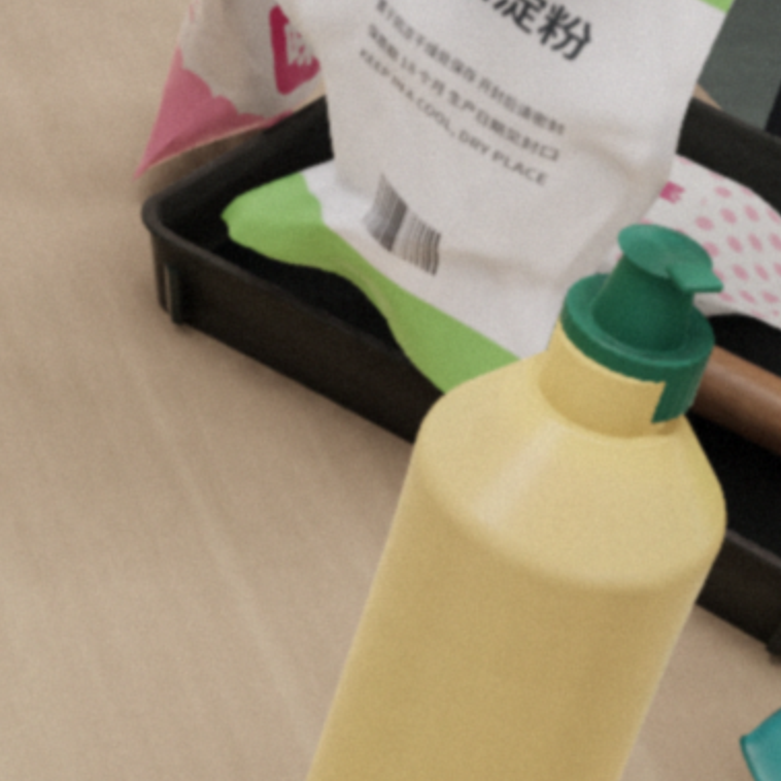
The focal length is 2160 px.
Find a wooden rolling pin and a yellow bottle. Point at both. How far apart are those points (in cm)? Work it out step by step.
Wooden rolling pin: at (728, 402), depth ≈ 76.2 cm
Yellow bottle: at (431, 728), depth ≈ 41.1 cm
Gap in the image plane ≈ 9.8 cm
Depth gap = 76.2 - 41.1 = 35.1 cm
Distance = √(gap in the image plane² + depth gap²) = √(9.8² + 35.1²) = 36.4 cm
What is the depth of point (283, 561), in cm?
65.7
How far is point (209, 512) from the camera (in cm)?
66.8
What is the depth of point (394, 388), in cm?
71.4
